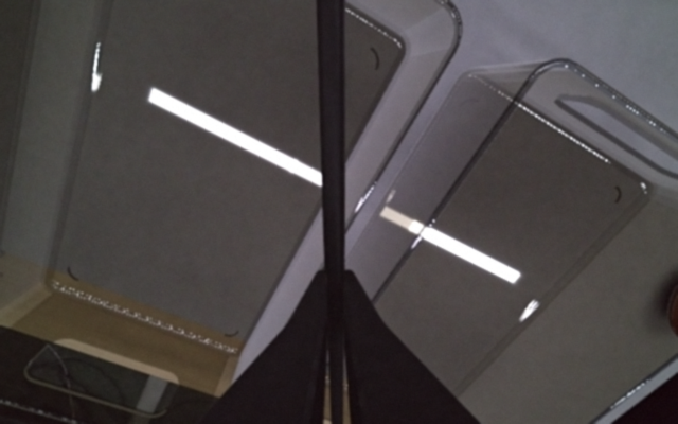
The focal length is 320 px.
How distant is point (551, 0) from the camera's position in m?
0.165

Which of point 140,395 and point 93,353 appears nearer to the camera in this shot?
point 93,353

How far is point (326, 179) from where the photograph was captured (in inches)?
3.49

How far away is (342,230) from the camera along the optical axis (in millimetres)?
95

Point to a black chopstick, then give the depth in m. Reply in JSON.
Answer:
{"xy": [333, 178], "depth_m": 0.088}

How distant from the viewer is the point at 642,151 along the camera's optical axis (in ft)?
0.645

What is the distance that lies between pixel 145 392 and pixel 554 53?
142.6 cm

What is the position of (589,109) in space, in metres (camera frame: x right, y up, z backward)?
(0.146, 0.060, -0.187)

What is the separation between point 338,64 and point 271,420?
7.3 centimetres

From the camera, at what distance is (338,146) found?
8.5 cm

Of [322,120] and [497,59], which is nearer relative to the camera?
[322,120]

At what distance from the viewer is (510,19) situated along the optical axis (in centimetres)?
16.8

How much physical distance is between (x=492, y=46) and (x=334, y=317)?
0.539ft

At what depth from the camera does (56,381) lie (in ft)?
3.698

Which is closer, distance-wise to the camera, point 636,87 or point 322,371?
point 322,371

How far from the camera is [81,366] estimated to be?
3.616 feet

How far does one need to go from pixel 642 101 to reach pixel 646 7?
0.159 feet

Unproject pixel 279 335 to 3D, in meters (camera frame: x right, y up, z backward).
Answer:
(-0.013, -0.026, -0.068)
